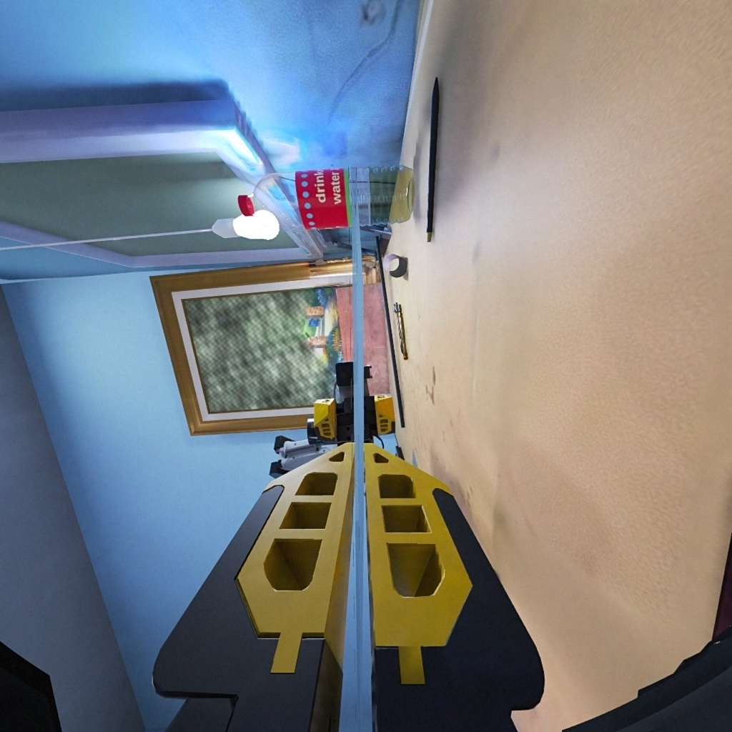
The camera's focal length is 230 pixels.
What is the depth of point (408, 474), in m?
0.075
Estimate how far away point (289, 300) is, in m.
1.155
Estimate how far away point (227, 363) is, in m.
1.231
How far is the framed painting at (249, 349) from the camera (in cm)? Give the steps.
True size ≈ 92.5 cm
Opposite edges: (170, 357), (341, 341)
Size in the image = √((341 - 170)² + (357 - 341)²) = 172 px
Distance from the camera = focal length × true size / size in the image = 230 × 92.5 / 172 = 123.7 cm
